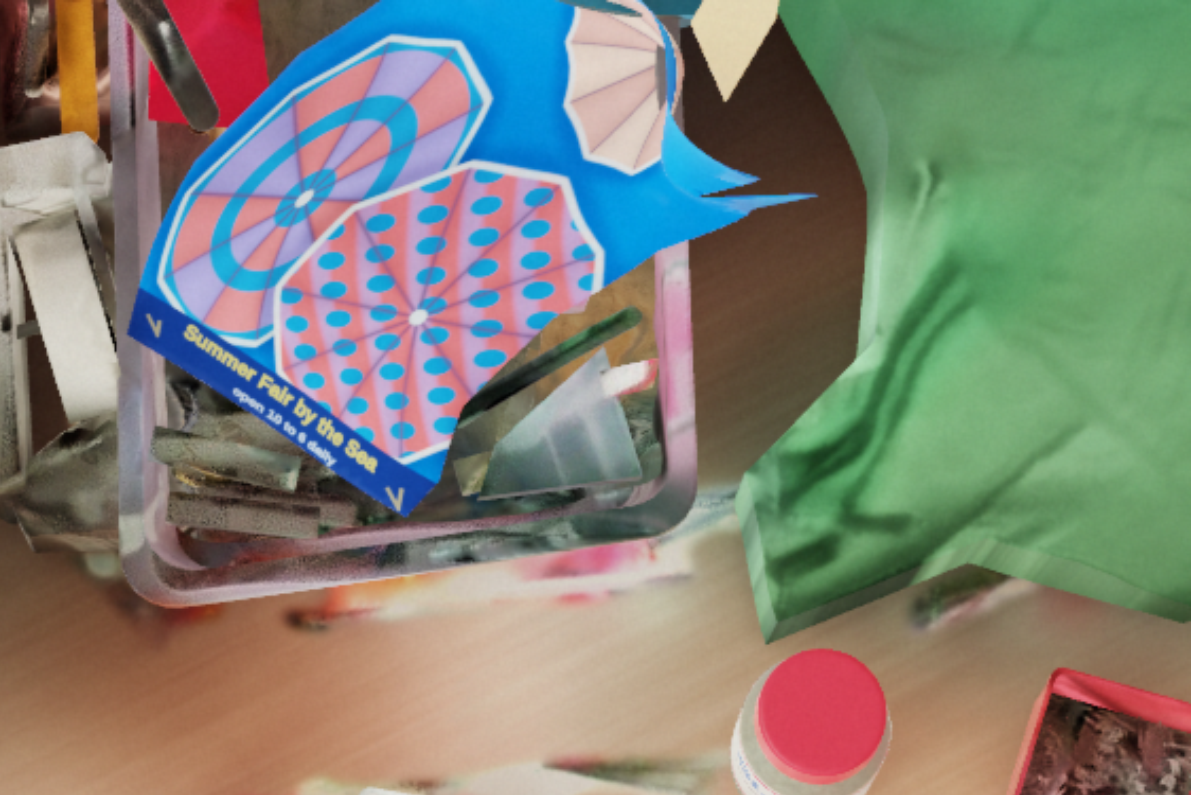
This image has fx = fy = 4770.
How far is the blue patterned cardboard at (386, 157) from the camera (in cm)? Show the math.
Actual span: about 16.2 cm
Edge pixels: (304, 51), (529, 339)
Span in the image = sqrt((529 - 304)^2 + (339 - 51)^2) = 365 px
Distance = focal length * actual span / span in the image = 4770 * 16.2 / 365 = 211.7 cm
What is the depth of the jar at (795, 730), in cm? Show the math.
Actual span: about 6.1 cm
Edge pixels: (744, 705), (876, 771)
Span in the image = sqrt((876 - 744)^2 + (771 - 705)^2) = 148 px
Distance = focal length * actual span / span in the image = 4770 * 6.1 / 148 = 196.6 cm
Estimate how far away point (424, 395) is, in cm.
196.7
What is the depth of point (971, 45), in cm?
201.5
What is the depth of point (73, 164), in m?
1.997
